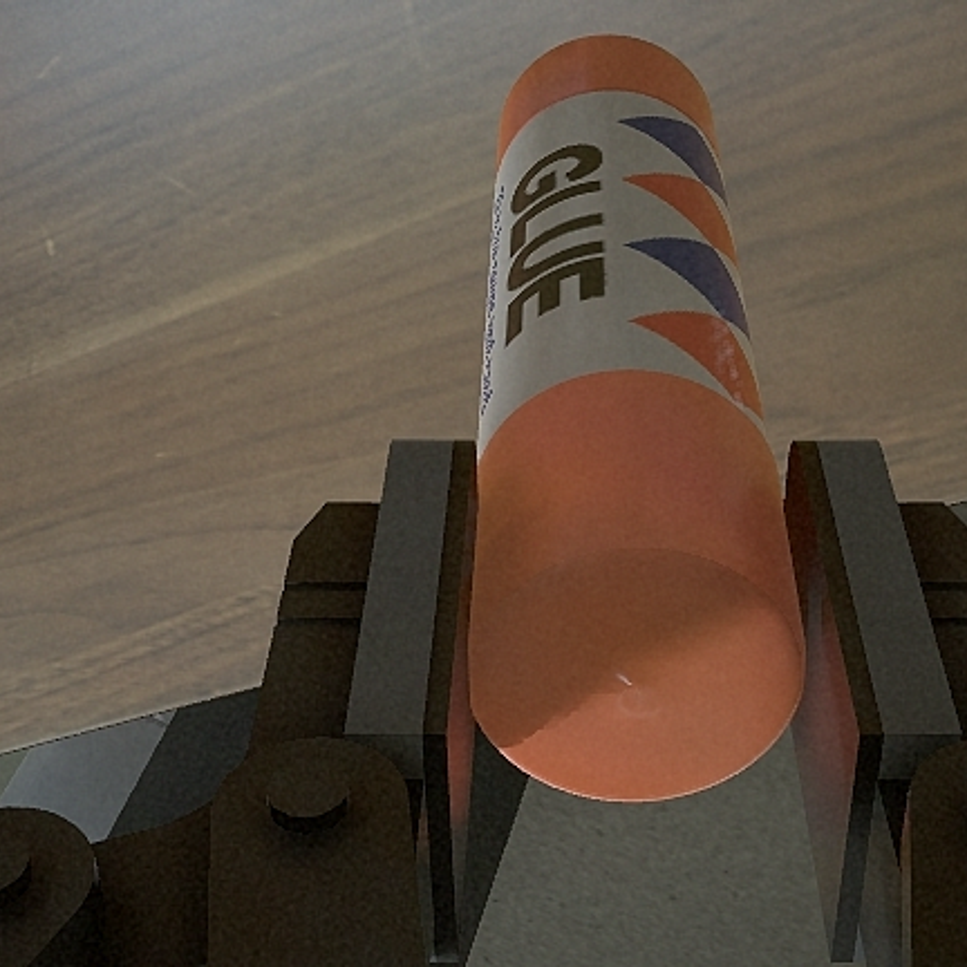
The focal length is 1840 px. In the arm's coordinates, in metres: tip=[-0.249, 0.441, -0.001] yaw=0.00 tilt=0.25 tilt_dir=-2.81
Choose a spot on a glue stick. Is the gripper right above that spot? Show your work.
Glue stick: at (609, 108)
Spot straight below the gripper: (718, 309)
Offset right in the image ≈ -0.017 m
Offset up in the image ≈ 0.004 m
Image right, in the arm's axes = (cos(yaw), sin(yaw)) = (cos(0.00), sin(0.00)) = (1.000, 0.000)
Image up, in the arm's axes = (-sin(yaw), cos(yaw)) = (0.000, 1.000)
Move = offset right × image right + offset up × image up = -0.017 × (1.000, 0.000) + 0.004 × (0.000, 1.000) = (-0.017, 0.004) m
New position = tip + move = (-0.249, 0.441) + (-0.017, 0.004) = (-0.266, 0.445) m
Length of the move = √((-0.017)² + 0.004²) = 0.017 m
Lined up (within 0.02 m)? 0.017 < 0.02, so yes
